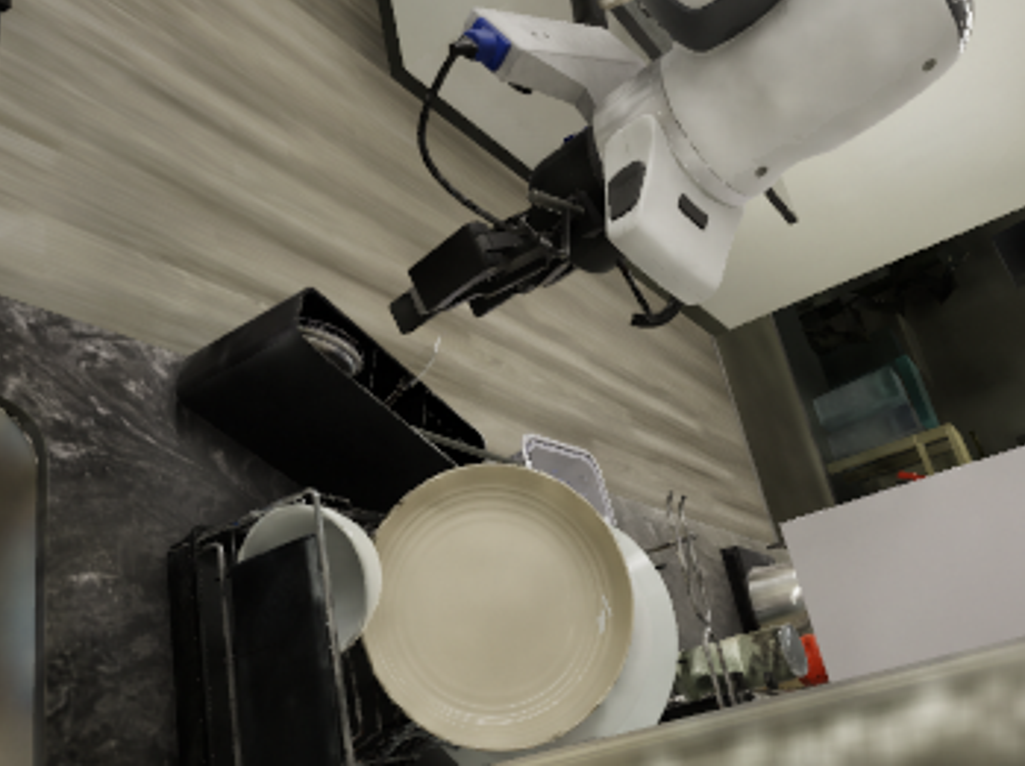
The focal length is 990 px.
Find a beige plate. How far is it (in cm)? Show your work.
Pixel: (500, 658)
Edge pixels: (497, 464), (497, 751)
Size in the image = 751 - 464 = 287 px
True size ≈ 22.6 cm
Depth = focal length · true size / size in the image = 990 · 22.6 / 287 = 78.0 cm
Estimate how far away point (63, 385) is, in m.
0.775
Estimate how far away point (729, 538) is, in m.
2.014
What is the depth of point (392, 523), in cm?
80.6
